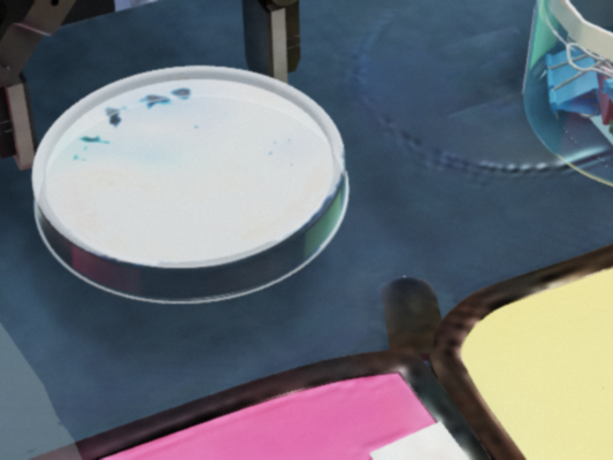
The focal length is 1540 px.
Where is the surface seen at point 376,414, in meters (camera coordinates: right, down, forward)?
(0.023, 0.060, 0.497)

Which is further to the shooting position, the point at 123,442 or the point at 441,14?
the point at 441,14

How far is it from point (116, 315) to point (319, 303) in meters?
0.07

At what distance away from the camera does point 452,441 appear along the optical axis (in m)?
0.49

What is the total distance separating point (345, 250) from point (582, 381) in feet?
0.33

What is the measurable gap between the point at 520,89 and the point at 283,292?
0.15m

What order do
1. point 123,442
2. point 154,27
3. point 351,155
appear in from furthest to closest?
point 154,27 > point 351,155 > point 123,442

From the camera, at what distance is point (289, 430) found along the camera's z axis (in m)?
0.49

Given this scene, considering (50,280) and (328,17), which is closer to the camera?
(50,280)

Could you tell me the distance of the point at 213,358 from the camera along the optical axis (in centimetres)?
51.8

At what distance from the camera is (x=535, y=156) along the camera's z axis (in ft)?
1.95

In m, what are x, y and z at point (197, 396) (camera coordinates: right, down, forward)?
(-0.036, 0.055, 0.505)

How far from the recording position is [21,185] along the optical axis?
579 mm

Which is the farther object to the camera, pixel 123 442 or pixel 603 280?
pixel 603 280

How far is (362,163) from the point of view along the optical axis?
59.1cm

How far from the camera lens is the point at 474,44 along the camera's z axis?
0.65 meters

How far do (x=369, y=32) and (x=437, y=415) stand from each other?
0.21 metres

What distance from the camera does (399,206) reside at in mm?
574

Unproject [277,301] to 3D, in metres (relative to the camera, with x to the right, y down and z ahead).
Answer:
(-0.010, 0.025, 0.537)

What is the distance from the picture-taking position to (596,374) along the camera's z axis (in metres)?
0.51

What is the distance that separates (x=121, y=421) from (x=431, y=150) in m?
0.17

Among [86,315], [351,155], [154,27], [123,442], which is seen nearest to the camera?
[123,442]

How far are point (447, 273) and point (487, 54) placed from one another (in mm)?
131
